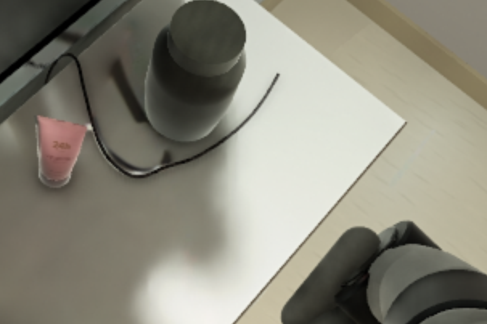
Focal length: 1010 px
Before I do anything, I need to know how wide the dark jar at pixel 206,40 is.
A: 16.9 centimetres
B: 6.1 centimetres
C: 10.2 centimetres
C

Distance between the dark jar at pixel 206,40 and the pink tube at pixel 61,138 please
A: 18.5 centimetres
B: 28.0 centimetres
A

